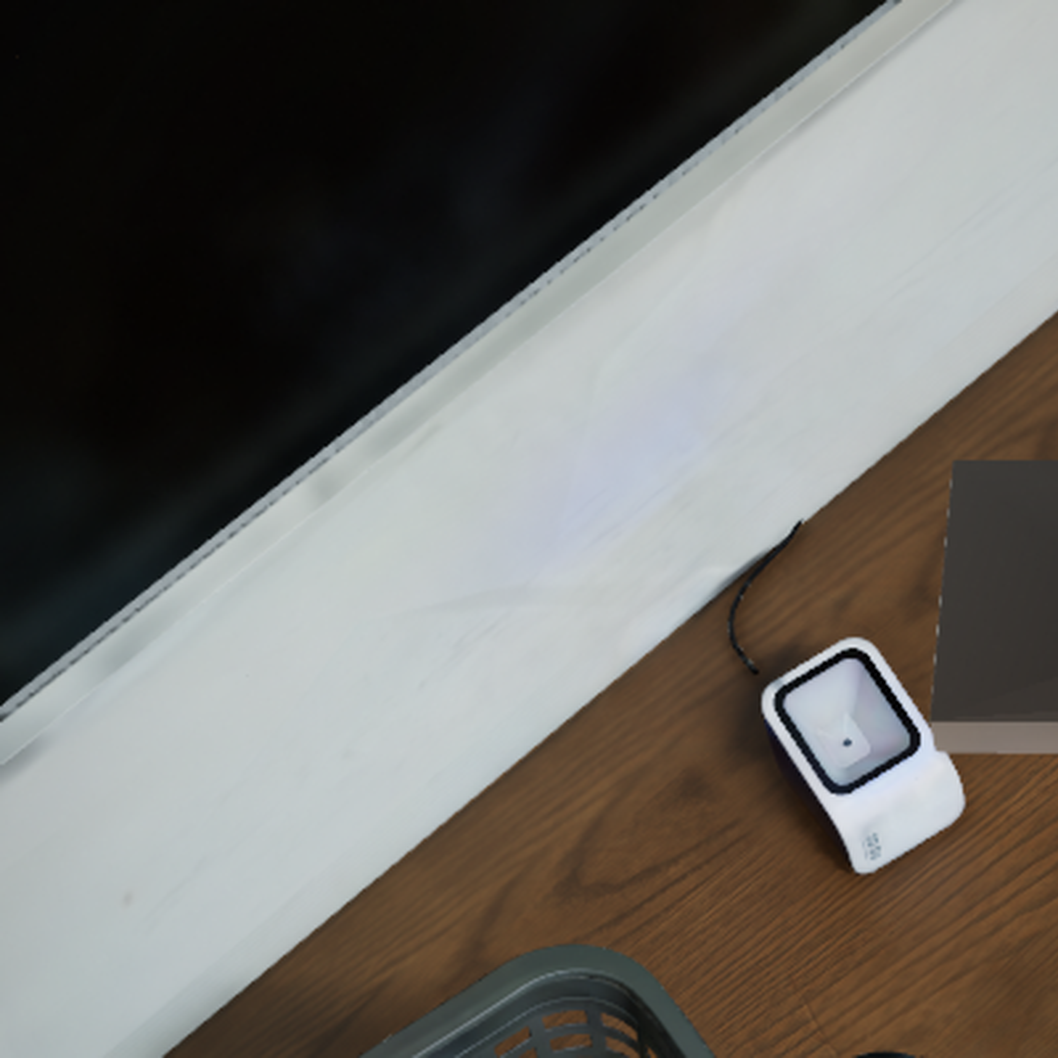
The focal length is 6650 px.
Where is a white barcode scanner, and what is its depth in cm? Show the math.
Pixel: (868, 789)
Opposite edges: (801, 667), (915, 846)
Apparent size = √((915 − 801)² + (846 − 667)²) = 212 px
Physical size ≈ 14.0 cm
Depth = focal length × physical size / apparent size = 6650 × 14.0 / 212 = 439.2 cm
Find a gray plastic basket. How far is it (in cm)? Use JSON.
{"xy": [591, 966], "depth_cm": 401.6}
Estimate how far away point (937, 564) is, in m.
4.503
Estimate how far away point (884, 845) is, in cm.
434.8
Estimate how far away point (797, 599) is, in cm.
450.0
